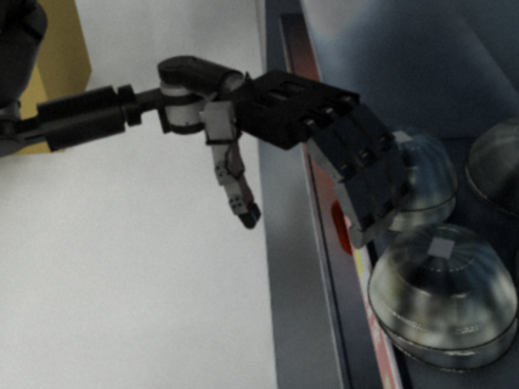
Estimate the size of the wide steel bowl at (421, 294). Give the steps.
Real span ≈ 13.3 cm
Opposite edges: (418, 346), (475, 232)
Span in pixels = √((475 - 418)² + (346 - 232)²) = 127 px
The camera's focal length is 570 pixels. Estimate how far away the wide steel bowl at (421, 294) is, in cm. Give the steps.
Distance = focal length · real span / span in pixels = 570 · 13.3 / 127 = 59.7 cm
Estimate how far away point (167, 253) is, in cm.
182.3
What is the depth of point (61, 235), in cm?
188.4
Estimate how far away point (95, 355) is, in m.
1.547
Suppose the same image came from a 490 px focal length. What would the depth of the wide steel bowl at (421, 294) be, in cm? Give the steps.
Distance = focal length · real span / span in pixels = 490 · 13.3 / 127 = 51.3 cm
